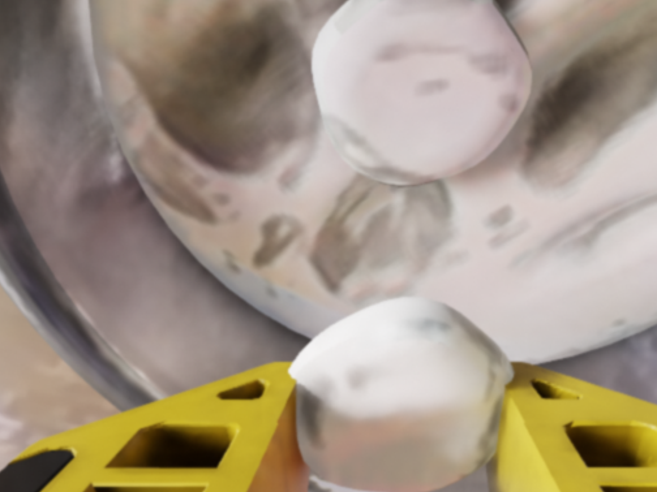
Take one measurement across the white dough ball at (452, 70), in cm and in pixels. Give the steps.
Real span ≈ 3.0 cm
Opposite edges: (319, 102), (527, 53)
Apparent span = sqrt((527 - 319)^2 + (102 - 53)^2) = 214 px
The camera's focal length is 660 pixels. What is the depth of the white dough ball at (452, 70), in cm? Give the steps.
Distance = focal length * real span / apparent span = 660 * 3.0 / 214 = 9.3 cm
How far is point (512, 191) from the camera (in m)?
0.11
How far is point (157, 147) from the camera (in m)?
0.10
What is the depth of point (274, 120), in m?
0.10
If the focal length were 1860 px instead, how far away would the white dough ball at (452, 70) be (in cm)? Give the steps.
Distance = focal length * real span / apparent span = 1860 * 3.0 / 214 = 26.1 cm
